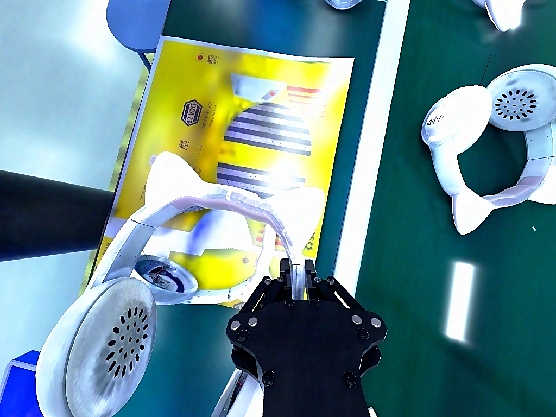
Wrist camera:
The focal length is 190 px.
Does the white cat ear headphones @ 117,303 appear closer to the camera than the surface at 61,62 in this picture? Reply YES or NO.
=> YES
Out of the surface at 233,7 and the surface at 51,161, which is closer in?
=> The surface at 233,7
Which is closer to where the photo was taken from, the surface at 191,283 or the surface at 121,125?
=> The surface at 191,283
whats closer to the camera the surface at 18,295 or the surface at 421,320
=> The surface at 421,320
